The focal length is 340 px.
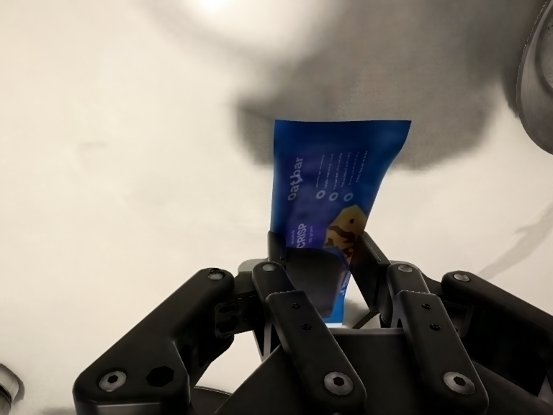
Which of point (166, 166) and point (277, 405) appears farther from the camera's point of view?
point (166, 166)

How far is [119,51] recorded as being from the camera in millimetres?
176

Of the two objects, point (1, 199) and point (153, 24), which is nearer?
point (153, 24)

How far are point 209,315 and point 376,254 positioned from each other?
71 millimetres

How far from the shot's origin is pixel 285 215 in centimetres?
15.0

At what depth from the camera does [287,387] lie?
7.6 centimetres

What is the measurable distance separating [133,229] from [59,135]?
0.080 metres

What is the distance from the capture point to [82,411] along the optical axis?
7.0cm

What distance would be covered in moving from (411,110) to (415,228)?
0.096m

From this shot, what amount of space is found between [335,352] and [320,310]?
4.68 inches

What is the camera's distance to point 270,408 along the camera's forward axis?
7.1 cm

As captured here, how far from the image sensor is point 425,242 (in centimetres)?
26.6

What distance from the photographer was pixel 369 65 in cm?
18.2

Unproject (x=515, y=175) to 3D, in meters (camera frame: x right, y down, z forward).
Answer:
(0.160, -0.021, 0.228)

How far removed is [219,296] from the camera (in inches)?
4.30

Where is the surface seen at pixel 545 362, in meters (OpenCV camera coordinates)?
(0.073, 0.042, 0.093)

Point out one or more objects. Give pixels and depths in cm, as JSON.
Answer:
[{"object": "blue packet", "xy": [307, 211], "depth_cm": 14.8}]

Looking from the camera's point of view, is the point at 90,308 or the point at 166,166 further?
the point at 90,308
